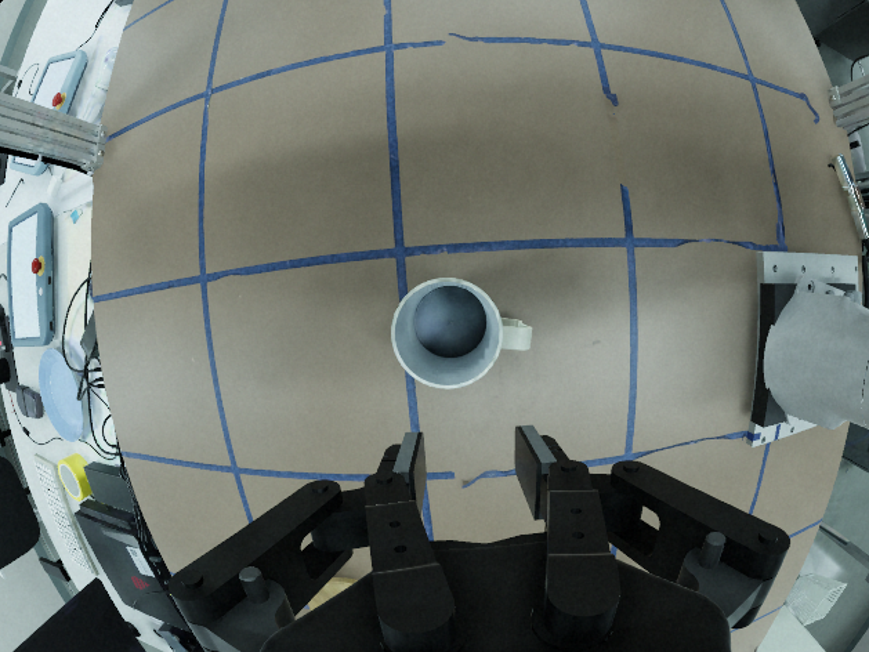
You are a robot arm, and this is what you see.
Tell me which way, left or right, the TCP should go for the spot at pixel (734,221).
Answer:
Right
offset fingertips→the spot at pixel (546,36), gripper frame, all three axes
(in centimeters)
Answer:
Right: 10.4 cm, up: 35.8 cm, forward: 23.1 cm
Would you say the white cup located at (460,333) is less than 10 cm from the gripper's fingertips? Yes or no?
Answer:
No
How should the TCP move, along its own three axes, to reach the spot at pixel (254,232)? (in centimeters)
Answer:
Left: 22.0 cm, up: 12.9 cm, forward: 24.4 cm
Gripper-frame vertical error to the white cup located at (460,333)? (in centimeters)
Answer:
Up: 2.0 cm
